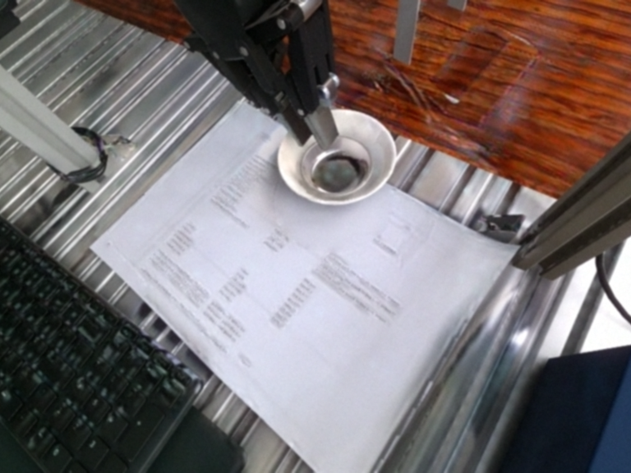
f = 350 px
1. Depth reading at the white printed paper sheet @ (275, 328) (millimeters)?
276 mm.
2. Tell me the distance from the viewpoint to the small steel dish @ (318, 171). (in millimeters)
324 mm.
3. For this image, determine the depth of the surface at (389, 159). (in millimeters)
296 mm.
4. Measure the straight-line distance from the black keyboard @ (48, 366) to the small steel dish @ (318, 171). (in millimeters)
270 mm.
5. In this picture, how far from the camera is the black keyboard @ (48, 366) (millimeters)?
267 mm.
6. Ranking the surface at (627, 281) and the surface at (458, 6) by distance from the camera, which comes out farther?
The surface at (458, 6).
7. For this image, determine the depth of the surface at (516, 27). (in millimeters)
380 mm.
